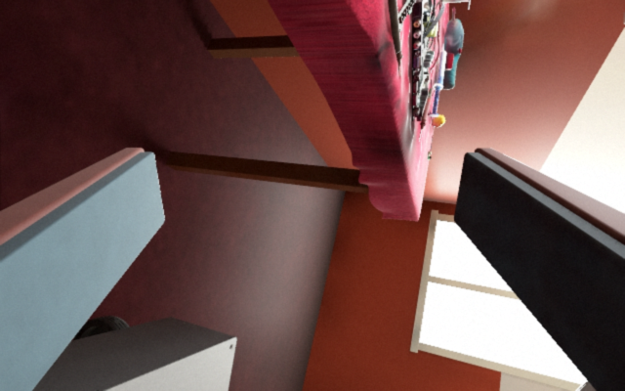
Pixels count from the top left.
<question>camera distance: the dark probe at pixel (395, 19) less than the surface at (49, 30)? (yes/no)</question>
<answer>yes</answer>
<question>The surface at (71, 18): how much farther than the surface at (539, 244)? Answer in cm. Use a full sentence.</question>
<answer>Depth-wise, the surface at (71, 18) exceeds the surface at (539, 244) by 75.2 centimeters.</answer>
<question>Could you estimate how far the surface at (529, 236) is from the camera? Answer in cm. Use a full sentence.</question>
<answer>The estimated depth of the surface at (529, 236) from the camera is 6.7 centimeters.</answer>
<question>In terms of depth, which comes first from the camera: the surface at (104, 44) or the surface at (63, 290)? Use a full sentence.</question>
<answer>Depth-wise, of the surface at (104, 44) and the surface at (63, 290), the nearer is the surface at (63, 290).</answer>
<question>In this picture, how far from the camera is the surface at (126, 357)? Answer in cm. Tell me briefly.</question>
<answer>The scene depth at the surface at (126, 357) is 65.8 centimeters.</answer>
<question>Report the point-to-point distance between the surface at (71, 18) and the dark probe at pixel (395, 19). Answer in cm. Use a full sentence.</question>
<answer>The vector from the surface at (71, 18) to the dark probe at pixel (395, 19) has a length of 79.1 centimeters.</answer>
